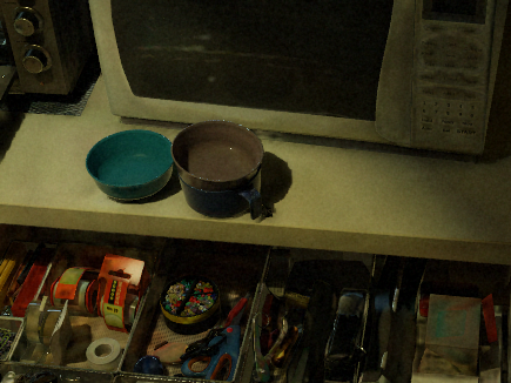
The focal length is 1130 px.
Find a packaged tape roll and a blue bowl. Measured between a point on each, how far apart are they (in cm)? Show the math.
Packaged tape roll: pixel (111, 303), depth ≈ 155.0 cm
Blue bowl: pixel (145, 153), depth ≈ 152.5 cm
Offset across the image ≈ 21.2 cm
Depth offset = 155.0 − 152.5 = 2.5 cm
Straight-line distance = √(offset across the image² + depth offset²) = √(21.2² + 2.5²) = 21.3 cm
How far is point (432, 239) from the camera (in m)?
1.399
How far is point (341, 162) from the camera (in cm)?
151.2
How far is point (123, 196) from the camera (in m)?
1.449
